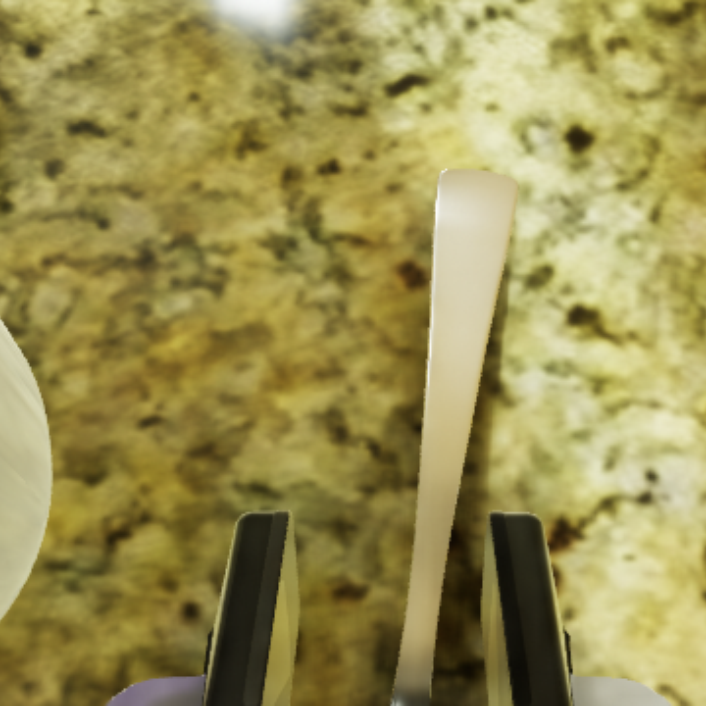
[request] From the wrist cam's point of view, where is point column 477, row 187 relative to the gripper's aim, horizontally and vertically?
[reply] 1.6 centimeters to the right / 3.2 centimeters up
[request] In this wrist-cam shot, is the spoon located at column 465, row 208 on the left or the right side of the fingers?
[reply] right
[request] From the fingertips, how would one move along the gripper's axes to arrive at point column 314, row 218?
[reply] 1.5 centimeters to the left / 2.7 centimeters up / 6.5 centimeters forward
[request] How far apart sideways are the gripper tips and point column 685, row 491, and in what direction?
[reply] 5.0 centimeters to the right
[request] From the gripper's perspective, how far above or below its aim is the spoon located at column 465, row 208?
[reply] 2.9 centimeters up
